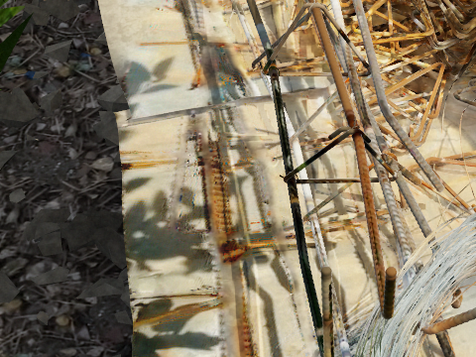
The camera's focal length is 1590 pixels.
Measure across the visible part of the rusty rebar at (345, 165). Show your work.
Actual size ≈ 11.8 cm
Opposite edges: (283, 179), (381, 158)
Size in the image = √((381 − 283)² + (179 − 158)²) = 100 px
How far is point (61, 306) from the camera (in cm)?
303.3
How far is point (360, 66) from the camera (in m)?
2.06
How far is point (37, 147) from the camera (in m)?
3.36
